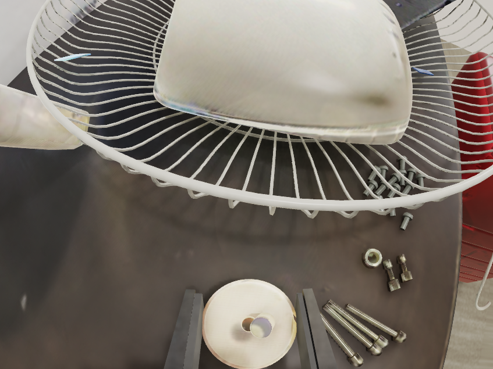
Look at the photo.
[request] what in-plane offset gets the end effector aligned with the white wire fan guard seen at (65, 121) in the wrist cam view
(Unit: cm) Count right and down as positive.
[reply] -7.8, -7.6
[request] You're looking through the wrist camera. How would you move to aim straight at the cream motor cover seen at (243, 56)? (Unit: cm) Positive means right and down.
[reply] -0.3, -9.5
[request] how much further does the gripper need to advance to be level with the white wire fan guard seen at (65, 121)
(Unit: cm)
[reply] 2.2
